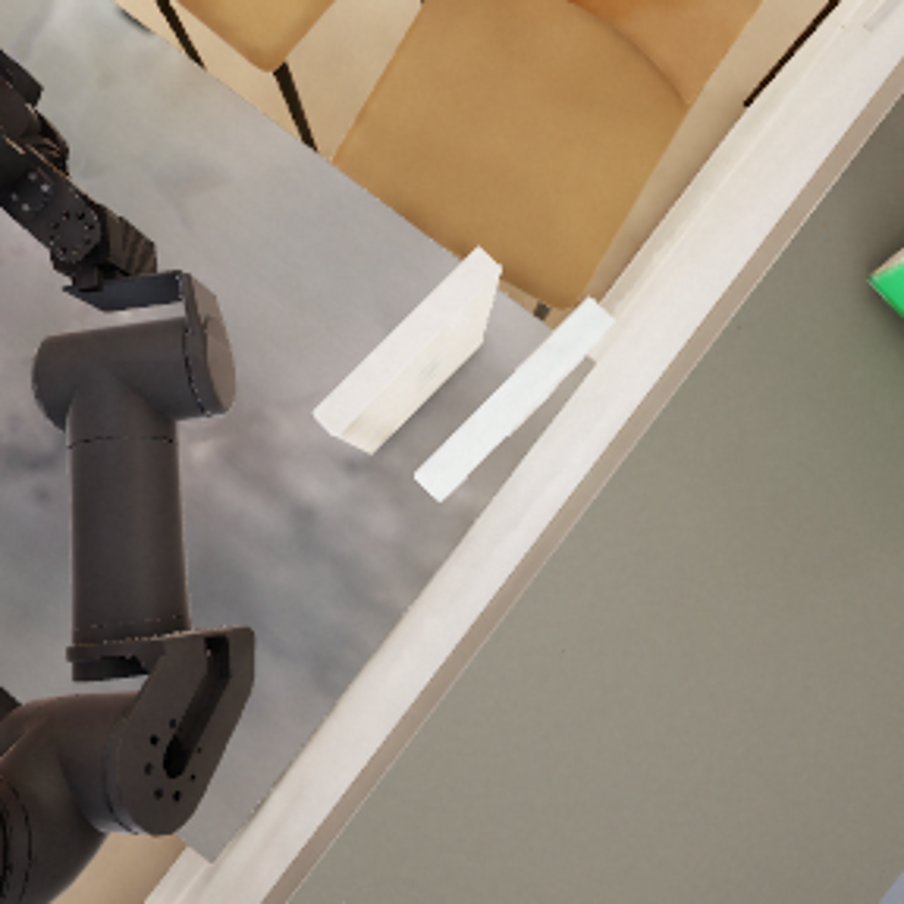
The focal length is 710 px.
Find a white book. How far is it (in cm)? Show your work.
Location: (453, 299)
Opposite edges: (339, 436), (498, 276)
Size in pixels = sqrt((498 - 339)^2 + (436 - 276)^2) = 226 px
True size: about 14.6 cm
Distance = focal length * true size / size in pixels = 710 * 14.6 / 226 = 45.9 cm
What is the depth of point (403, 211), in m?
0.976
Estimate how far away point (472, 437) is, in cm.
44.7
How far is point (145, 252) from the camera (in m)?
0.541
